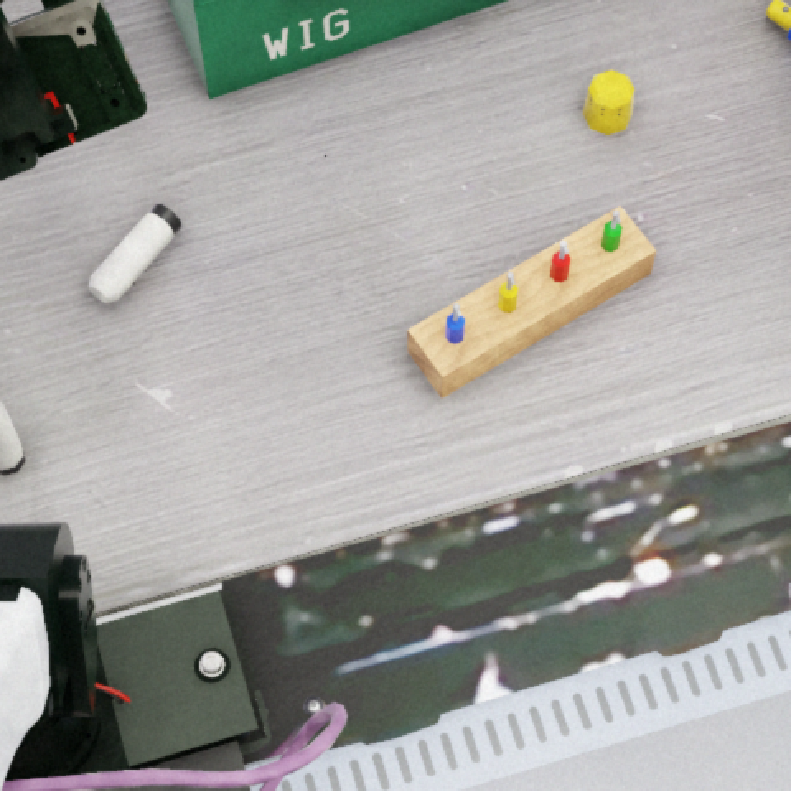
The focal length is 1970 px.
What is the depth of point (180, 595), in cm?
95.2
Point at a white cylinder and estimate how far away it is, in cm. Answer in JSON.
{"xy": [2, 455], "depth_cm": 95.7}
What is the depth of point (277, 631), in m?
0.944
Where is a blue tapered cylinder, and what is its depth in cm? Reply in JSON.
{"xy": [781, 14], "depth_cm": 108.9}
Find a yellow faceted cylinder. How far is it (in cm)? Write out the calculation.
Location: (612, 117)
Opposite edges: (599, 133), (620, 72)
Apparent size = sqrt((620 - 599)**2 + (133 - 72)**2) = 65 px
Real size ~ 3.5 cm
Distance = focal length * real size / apparent size = 1970 * 3.5 / 65 = 106.1 cm
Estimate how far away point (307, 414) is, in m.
0.995
